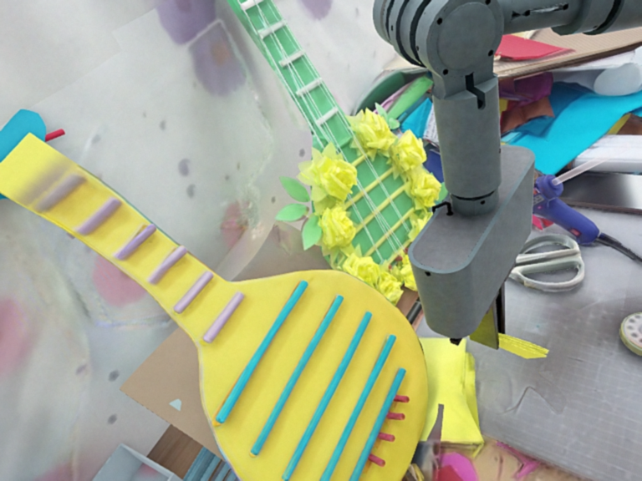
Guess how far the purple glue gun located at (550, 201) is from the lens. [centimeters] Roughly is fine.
approx. 59 cm
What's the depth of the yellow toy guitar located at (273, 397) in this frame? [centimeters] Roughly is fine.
approx. 40 cm
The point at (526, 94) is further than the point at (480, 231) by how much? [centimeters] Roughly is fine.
approx. 36 cm
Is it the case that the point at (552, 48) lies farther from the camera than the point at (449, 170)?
yes
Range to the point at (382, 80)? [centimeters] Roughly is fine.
approx. 82 cm
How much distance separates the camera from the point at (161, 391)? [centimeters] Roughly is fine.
approx. 47 cm
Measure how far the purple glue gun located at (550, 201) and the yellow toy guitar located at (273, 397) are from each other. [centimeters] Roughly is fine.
approx. 43 cm
